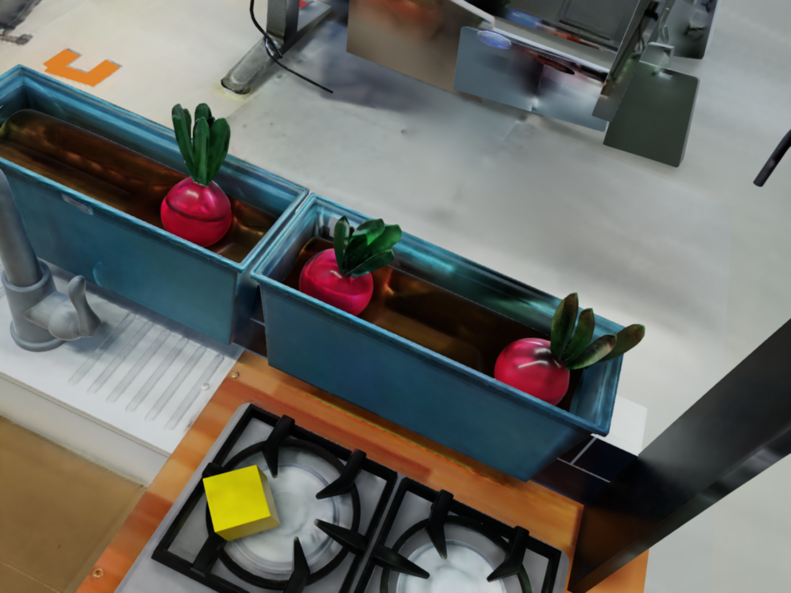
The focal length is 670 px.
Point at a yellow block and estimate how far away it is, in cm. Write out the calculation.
Location: (250, 510)
Edge pixels: (232, 471), (249, 534)
Apparent span = sqrt((249 - 232)**2 + (534 - 471)**2) = 65 px
True span ~ 4.7 cm
Depth = focal length * true span / apparent span = 670 * 4.7 / 65 = 48.4 cm
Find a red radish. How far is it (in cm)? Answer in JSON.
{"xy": [348, 282], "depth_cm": 47.8}
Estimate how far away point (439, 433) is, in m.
0.533
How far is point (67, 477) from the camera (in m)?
0.607
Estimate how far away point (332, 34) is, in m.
2.090
